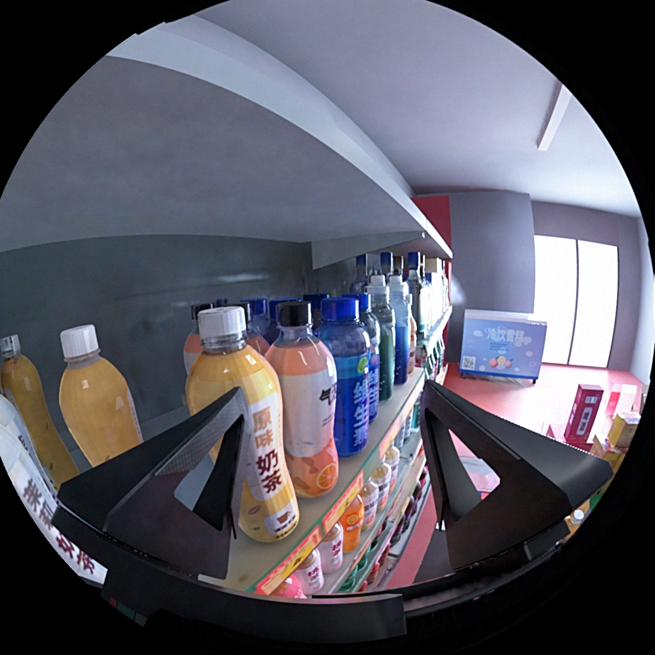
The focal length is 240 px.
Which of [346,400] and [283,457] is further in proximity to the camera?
[346,400]

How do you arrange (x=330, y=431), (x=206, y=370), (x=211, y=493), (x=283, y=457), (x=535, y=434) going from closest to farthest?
(x=535, y=434) < (x=211, y=493) < (x=206, y=370) < (x=283, y=457) < (x=330, y=431)

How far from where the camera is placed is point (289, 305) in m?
0.188

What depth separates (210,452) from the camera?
0.140 meters

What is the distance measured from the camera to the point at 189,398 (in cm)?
12.9

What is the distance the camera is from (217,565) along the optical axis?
0.159 ft

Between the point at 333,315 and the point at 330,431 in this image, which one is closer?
the point at 330,431

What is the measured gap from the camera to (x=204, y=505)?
2.58 inches

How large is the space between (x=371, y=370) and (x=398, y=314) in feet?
0.522

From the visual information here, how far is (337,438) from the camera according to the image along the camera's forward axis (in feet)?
0.893

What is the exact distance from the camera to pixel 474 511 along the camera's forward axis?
1.94 inches

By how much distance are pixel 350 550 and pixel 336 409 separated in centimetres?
39.0

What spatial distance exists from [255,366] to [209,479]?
0.253ft

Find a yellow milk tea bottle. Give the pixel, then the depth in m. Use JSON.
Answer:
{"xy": [104, 431], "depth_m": 0.105}

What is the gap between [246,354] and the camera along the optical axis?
0.468ft

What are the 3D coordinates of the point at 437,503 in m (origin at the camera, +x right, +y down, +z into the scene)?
(0.042, 0.068, 0.069)

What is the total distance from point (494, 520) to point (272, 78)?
1.639 metres

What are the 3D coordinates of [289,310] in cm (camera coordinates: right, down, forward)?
(-3.0, -1.3, 18.9)
